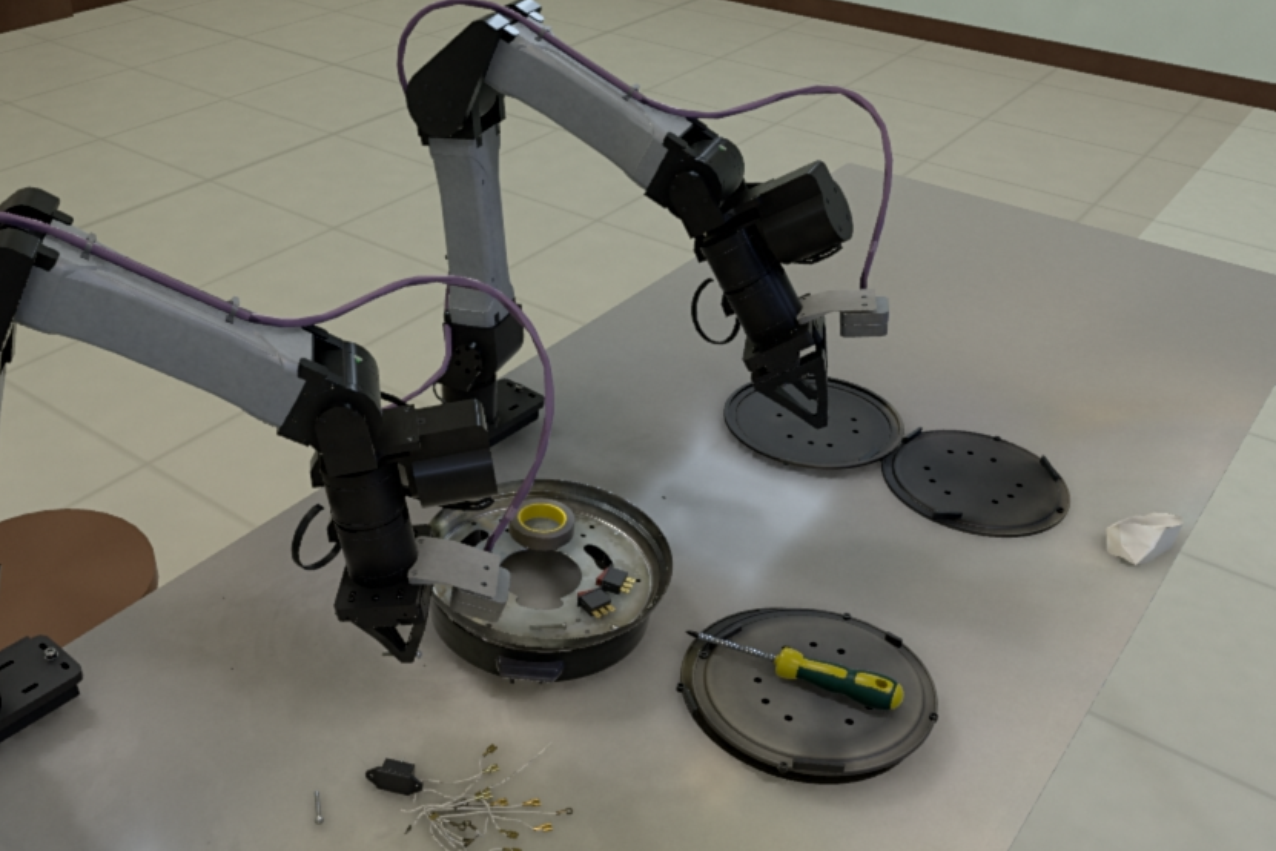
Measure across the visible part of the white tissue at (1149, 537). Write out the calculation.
True size ≈ 7.2 cm
Endpoints: (1107, 545), (1177, 533)
Apparent size = √((1177 − 1107)² + (545 − 533)²) = 71 px
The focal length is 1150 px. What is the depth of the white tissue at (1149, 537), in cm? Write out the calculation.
Depth = focal length × true size / apparent size = 1150 × 7.2 / 71 = 116.6 cm
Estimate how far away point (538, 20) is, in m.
1.035
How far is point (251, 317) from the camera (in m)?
0.756
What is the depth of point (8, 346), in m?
0.778
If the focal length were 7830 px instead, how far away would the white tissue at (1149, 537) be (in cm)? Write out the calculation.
Depth = focal length × true size / apparent size = 7830 × 7.2 / 71 = 794.0 cm
